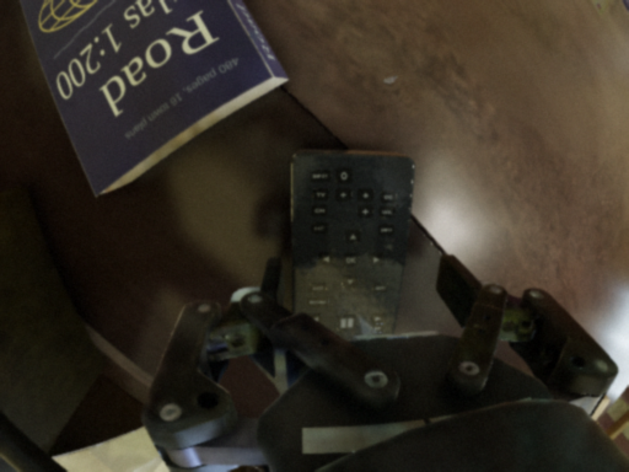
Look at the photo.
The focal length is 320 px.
Question: Can you tell how far the spot at pixel (x=318, y=73) is from the camera, in centimeters?
Answer: approx. 15.1 centimetres

Question: Can you tell how far the spot at pixel (x=374, y=140) is from the camera, in centimeters?
Answer: approx. 16.3 centimetres

Question: Can you tell how far the spot at pixel (x=468, y=19) is from the camera, in centimeters?
Answer: approx. 15.0 centimetres

Question: Can you tell how far the spot at pixel (x=614, y=242) is from the camera, in centimeters?
Answer: approx. 20.4 centimetres

